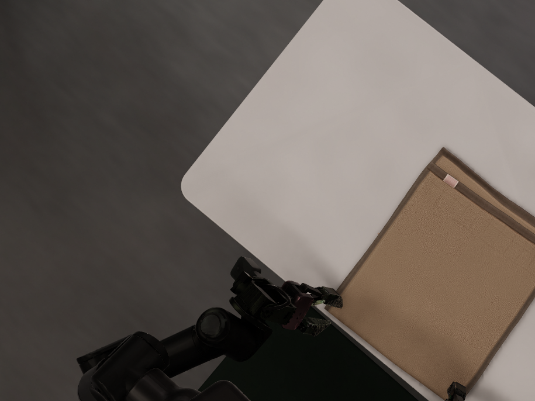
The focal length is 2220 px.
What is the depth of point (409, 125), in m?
4.523
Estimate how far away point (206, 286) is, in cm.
538.6
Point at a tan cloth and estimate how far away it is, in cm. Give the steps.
Pixel: (437, 311)
Opposite edges: (389, 359), (506, 197)
Apparent size = √((506 - 389)² + (359 - 197)²) = 200 px
Real size ≈ 40.3 cm
Depth = focal length · real size / apparent size = 2220 · 40.3 / 200 = 447.3 cm
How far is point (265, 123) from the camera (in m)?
4.587
